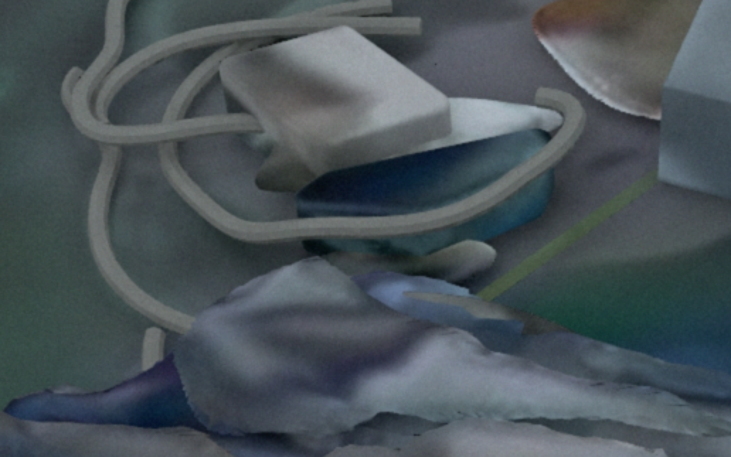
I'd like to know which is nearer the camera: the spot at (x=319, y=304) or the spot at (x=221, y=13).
The spot at (x=319, y=304) is closer.
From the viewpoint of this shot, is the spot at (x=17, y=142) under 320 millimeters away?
no
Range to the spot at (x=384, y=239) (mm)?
724 millimeters, roughly.
